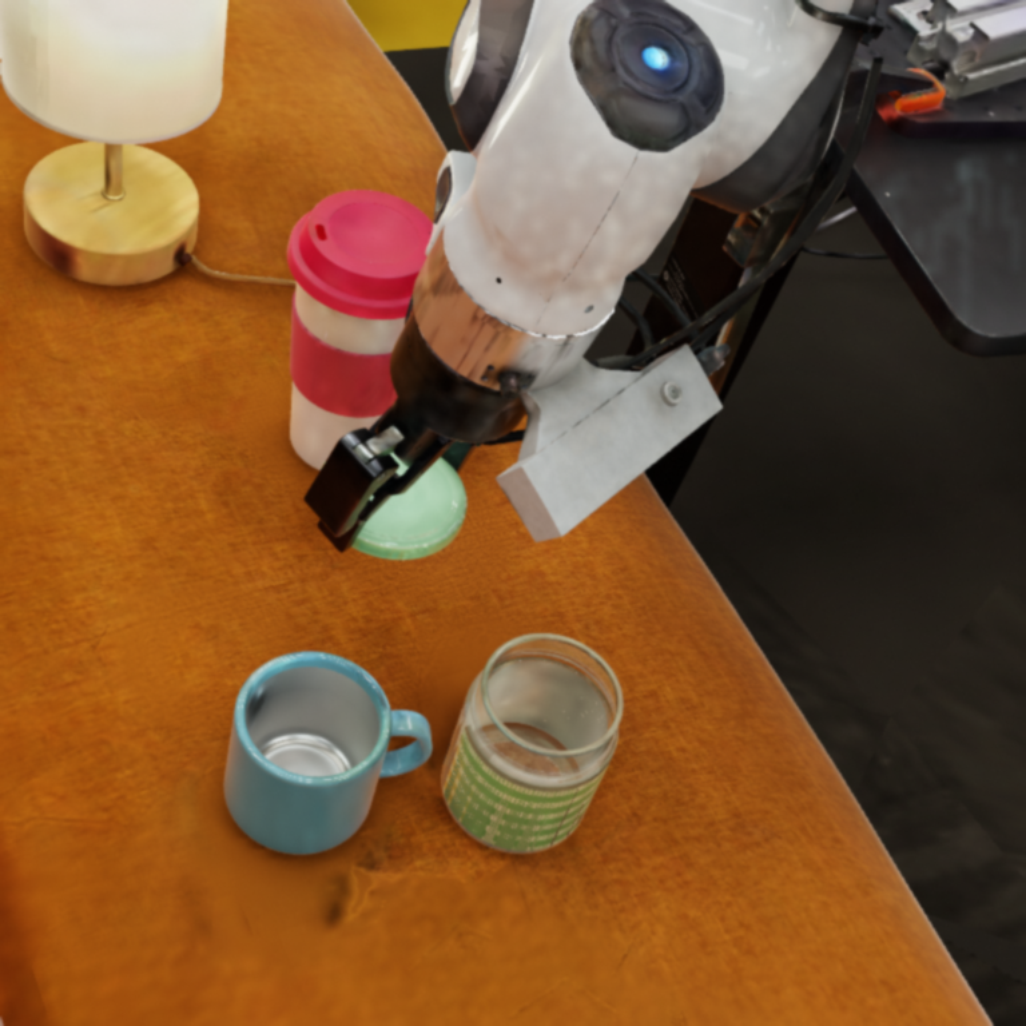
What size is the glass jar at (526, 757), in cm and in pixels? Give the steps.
Physical size ~ 12.7 cm
Endpoints: (490, 848), (573, 640)
Apparent size = sqrt((573 - 490)**2 + (848 - 640)**2) = 224 px
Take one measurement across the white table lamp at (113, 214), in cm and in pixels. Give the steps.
Physical size ~ 11.8 cm
Endpoints: (24, 208), (197, 220)
Apparent size = sqrt((197 - 24)**2 + (220 - 208)**2) = 173 px
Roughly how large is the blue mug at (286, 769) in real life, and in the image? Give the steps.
Physical size ~ 11.0 cm
Endpoints: (235, 822), (375, 680)
Apparent size = sqrt((375 - 235)**2 + (822 - 680)**2) = 199 px
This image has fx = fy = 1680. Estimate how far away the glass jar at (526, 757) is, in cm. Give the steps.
Depth = focal length * physical size / apparent size = 1680 * 12.7 / 224 = 95.2 cm
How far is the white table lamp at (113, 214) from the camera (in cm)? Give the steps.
Depth = focal length * physical size / apparent size = 1680 * 11.8 / 173 = 114.6 cm
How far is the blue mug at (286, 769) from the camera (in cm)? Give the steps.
Depth = focal length * physical size / apparent size = 1680 * 11.0 / 199 = 92.9 cm
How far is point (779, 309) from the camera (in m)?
2.055
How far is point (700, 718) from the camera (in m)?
1.051
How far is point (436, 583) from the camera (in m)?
1.064
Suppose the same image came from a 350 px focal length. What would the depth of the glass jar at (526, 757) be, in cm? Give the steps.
Depth = focal length * physical size / apparent size = 350 * 12.7 / 224 = 19.8 cm
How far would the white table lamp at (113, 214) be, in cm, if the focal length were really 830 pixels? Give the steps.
Depth = focal length * physical size / apparent size = 830 * 11.8 / 173 = 56.6 cm
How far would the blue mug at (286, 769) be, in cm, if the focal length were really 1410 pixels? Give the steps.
Depth = focal length * physical size / apparent size = 1410 * 11.0 / 199 = 77.9 cm
